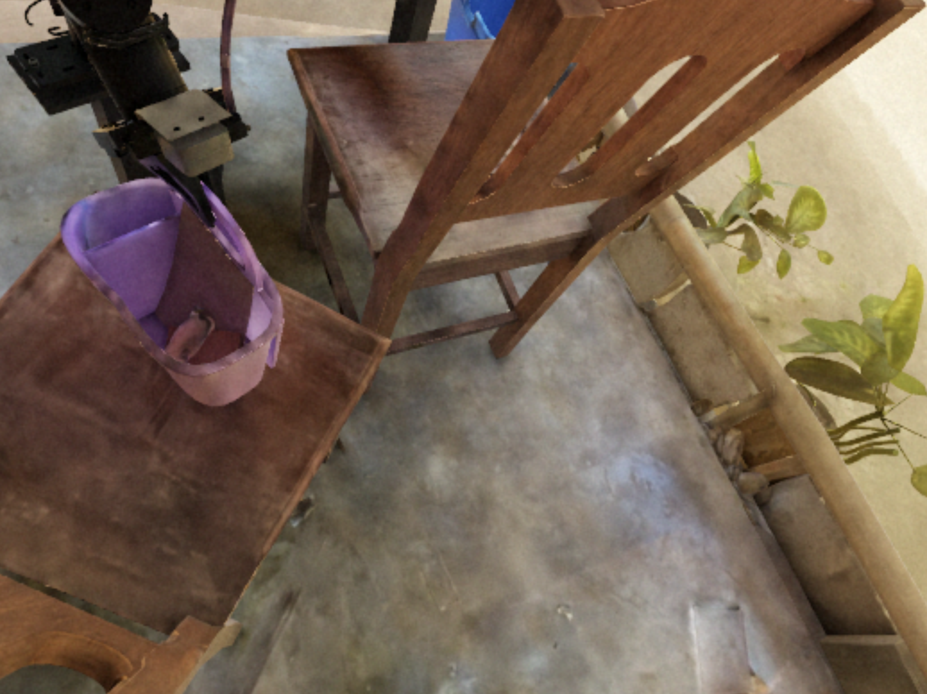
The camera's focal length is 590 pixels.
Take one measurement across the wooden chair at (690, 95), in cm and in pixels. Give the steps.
Real size ≈ 100.4 cm
Endpoints: (300, 237), (919, 12)
Apparent size = √((919 − 300)² + (237 − 12)²) = 659 px
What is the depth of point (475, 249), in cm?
90.2
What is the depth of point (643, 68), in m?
0.526
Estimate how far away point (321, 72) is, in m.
0.951
